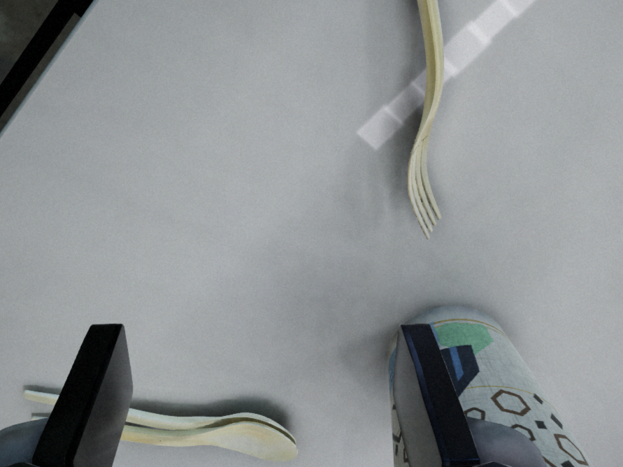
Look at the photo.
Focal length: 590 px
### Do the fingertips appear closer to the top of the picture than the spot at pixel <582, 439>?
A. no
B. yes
B

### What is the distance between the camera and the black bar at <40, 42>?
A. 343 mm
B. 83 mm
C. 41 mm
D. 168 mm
A

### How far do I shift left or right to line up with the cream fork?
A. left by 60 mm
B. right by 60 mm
B

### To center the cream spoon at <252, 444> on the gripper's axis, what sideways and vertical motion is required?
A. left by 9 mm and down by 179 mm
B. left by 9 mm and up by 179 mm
A

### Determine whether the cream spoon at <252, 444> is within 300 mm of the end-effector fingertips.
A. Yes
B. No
A

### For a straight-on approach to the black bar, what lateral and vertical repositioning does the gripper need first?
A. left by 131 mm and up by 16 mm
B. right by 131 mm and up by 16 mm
A

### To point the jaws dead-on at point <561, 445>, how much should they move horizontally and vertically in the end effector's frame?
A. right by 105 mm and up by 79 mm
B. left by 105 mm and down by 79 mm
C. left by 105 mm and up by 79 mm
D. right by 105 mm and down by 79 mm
D

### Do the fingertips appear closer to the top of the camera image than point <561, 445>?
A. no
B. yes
B

